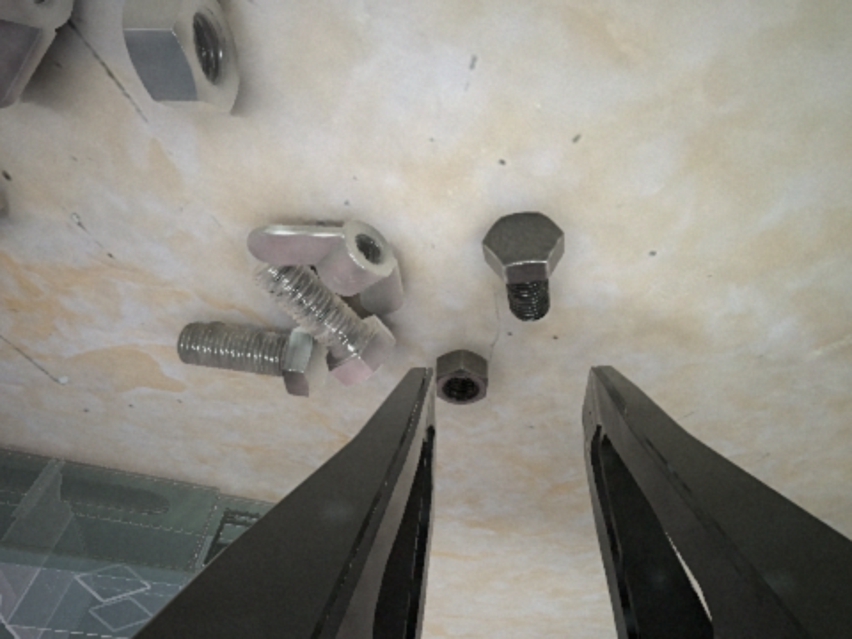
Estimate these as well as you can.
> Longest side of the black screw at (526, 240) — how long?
roughly 3.1 centimeters
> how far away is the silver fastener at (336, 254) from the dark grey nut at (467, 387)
roughly 8.3 centimeters
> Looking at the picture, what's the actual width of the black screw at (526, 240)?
roughly 2.1 centimeters
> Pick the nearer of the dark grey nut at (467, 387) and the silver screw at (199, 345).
the silver screw
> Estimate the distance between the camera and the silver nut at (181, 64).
roughly 10.0 centimeters
